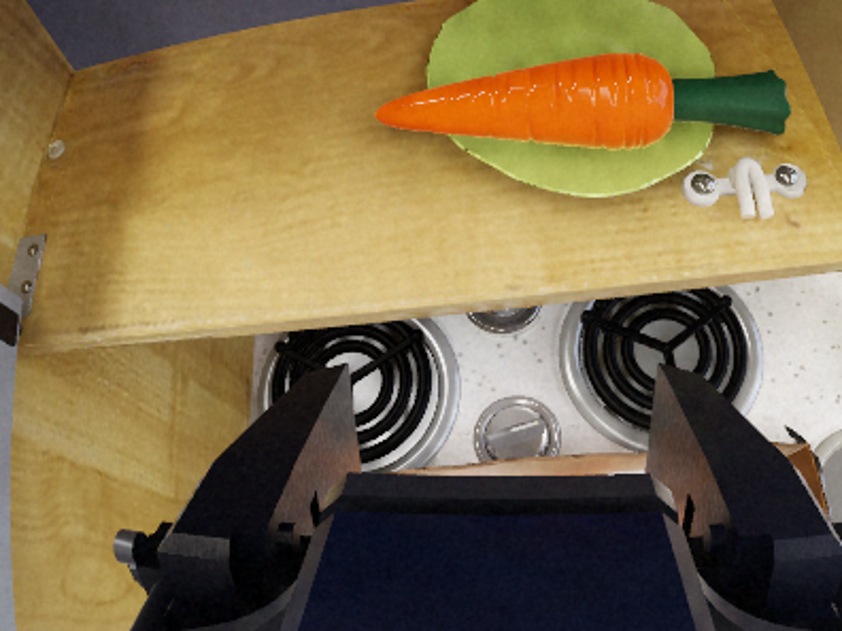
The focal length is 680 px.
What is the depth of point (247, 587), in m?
0.076
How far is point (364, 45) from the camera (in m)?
0.241
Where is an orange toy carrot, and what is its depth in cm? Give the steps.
Location: (626, 115)
Opposite edges: (582, 57), (582, 146)
Apparent span = 146 − 57 = 89 px
Actual span ≈ 2.6 cm
Distance = focal length × actual span / apparent span = 680 × 2.6 / 89 = 19.9 cm
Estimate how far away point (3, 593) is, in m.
0.146
